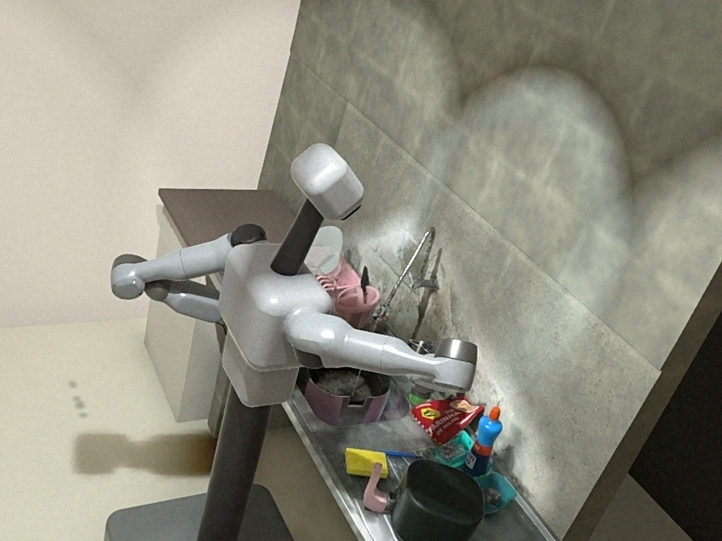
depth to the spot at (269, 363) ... 1.91 meters
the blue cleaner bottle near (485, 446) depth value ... 2.17 meters
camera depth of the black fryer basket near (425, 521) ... 1.94 meters
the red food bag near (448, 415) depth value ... 2.38 meters
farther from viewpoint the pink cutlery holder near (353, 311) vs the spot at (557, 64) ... the pink cutlery holder near (353, 311)
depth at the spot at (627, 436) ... 1.95 meters
